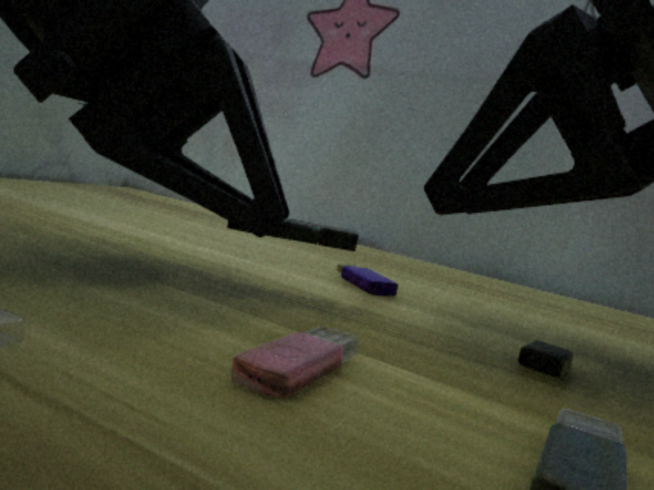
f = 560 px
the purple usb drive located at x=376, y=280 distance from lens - 303 millimetres
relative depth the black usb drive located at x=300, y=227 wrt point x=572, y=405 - 63 millimetres
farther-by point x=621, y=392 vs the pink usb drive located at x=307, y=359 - 44 millimetres
